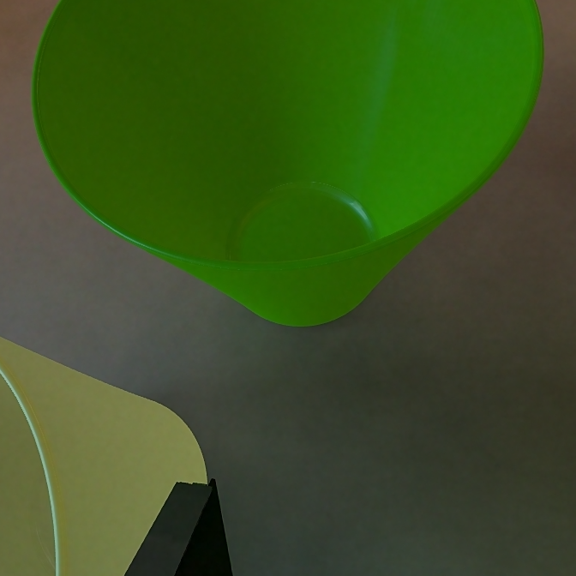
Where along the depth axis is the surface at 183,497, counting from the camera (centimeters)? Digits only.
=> 5.5
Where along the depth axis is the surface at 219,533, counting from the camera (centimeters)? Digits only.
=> 5.0
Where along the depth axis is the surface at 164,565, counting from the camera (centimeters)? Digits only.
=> 4.5
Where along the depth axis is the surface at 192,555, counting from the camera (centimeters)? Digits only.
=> 4.7
